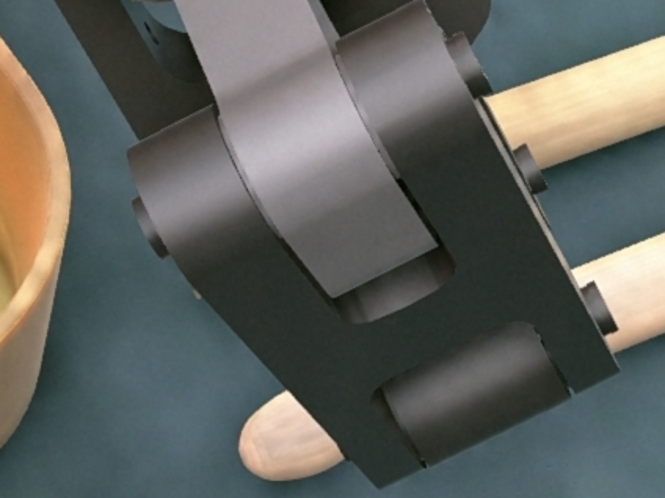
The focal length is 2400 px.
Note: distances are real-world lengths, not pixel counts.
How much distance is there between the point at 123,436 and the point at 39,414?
0.047 feet

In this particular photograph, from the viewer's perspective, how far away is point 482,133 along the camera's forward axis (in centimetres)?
16.9

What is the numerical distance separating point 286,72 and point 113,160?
24.9 centimetres

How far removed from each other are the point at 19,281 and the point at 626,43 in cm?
12.0

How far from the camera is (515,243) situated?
185 mm

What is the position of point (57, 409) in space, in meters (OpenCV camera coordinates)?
(-0.046, 0.027, 0.397)

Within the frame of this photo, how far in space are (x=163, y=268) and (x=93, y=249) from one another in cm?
1.3

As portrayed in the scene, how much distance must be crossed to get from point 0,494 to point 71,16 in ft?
0.639

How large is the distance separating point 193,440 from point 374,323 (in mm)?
211

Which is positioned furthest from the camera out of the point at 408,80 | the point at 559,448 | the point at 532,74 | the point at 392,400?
the point at 532,74

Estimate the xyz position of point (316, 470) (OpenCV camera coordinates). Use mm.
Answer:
(-3, 36, 384)

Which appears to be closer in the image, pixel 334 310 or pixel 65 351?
pixel 334 310

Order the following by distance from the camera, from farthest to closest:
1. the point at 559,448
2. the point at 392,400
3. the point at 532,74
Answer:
the point at 532,74 > the point at 559,448 > the point at 392,400

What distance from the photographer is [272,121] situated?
0.554 feet

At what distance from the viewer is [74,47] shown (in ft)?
1.404

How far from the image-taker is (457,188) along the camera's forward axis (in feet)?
0.572

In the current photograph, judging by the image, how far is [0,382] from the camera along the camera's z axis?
0.359m

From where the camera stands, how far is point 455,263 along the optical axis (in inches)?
7.26

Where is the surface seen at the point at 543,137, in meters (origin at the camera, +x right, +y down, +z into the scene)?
(0.036, -0.019, 0.407)

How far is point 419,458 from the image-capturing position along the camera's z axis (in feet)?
0.704

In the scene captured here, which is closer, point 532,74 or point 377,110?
point 377,110

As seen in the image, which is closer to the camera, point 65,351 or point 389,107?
point 389,107

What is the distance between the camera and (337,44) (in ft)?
0.561
